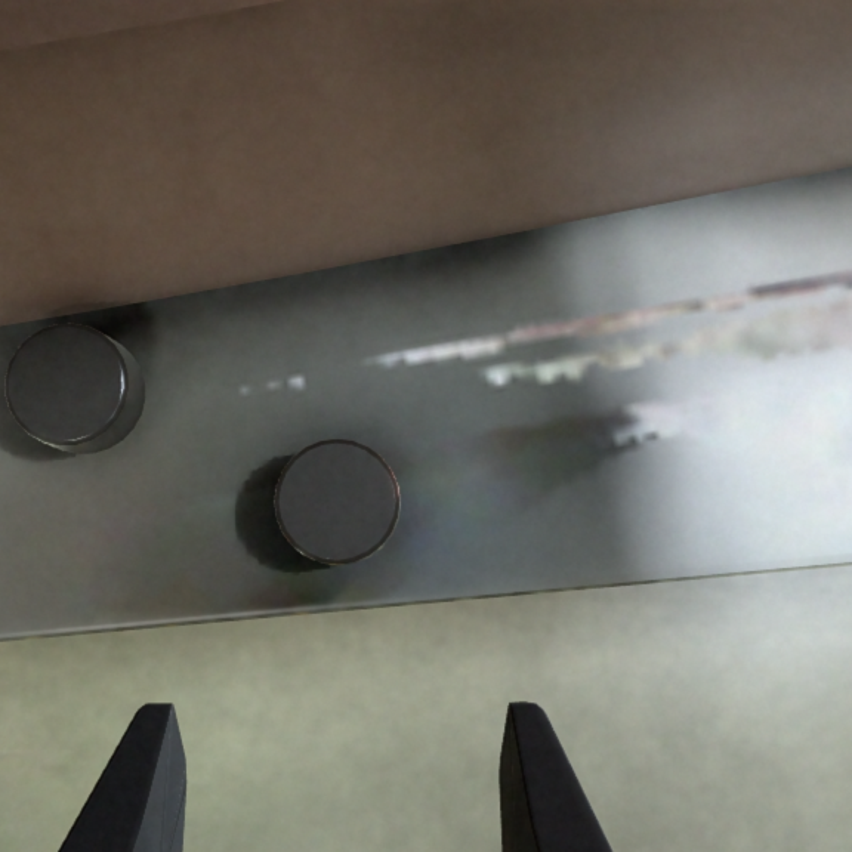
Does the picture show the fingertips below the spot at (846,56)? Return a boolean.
True.

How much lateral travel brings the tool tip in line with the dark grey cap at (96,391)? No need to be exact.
Left by 3 cm.

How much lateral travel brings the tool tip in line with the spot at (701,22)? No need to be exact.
Right by 3 cm.

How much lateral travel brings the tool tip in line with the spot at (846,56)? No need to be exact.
Right by 5 cm.

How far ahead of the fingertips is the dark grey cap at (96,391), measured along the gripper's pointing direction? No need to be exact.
5 cm.

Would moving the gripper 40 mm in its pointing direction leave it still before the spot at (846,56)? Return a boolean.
True

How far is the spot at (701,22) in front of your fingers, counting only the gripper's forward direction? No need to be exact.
4 cm.

